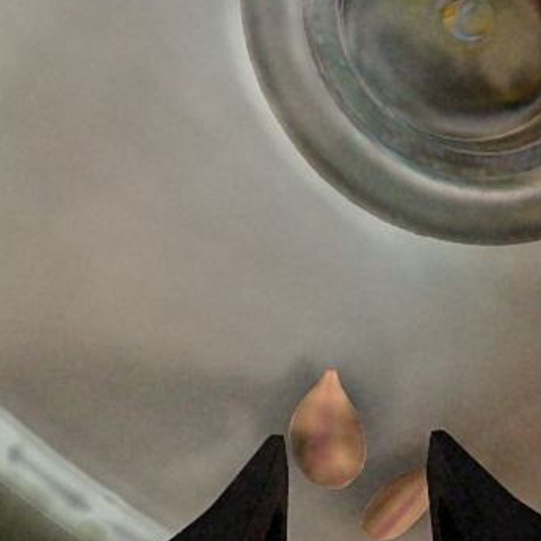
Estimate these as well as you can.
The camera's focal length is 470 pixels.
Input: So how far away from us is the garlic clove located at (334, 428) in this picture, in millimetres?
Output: 103 mm
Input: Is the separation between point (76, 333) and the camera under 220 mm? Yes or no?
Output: yes
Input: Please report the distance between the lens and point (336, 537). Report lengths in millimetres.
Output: 133 mm
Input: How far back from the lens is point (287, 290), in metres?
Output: 0.107 m
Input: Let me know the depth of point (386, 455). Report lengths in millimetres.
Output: 121 mm
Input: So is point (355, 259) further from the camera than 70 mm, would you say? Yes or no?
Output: yes
